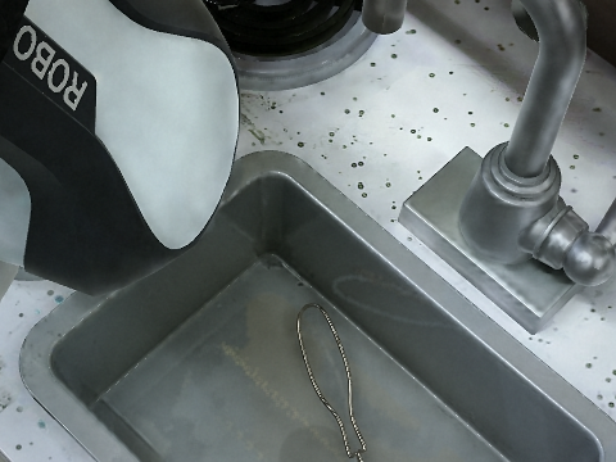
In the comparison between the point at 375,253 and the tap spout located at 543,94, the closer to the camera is the tap spout located at 543,94.
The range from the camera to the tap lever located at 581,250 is 59.2 centimeters.
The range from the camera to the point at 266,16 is 70.3 centimeters.
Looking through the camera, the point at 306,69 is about 69.1 centimeters away.
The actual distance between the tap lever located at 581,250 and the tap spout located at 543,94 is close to 9.4 centimeters.
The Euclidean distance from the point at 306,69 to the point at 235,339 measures 15.1 centimeters.
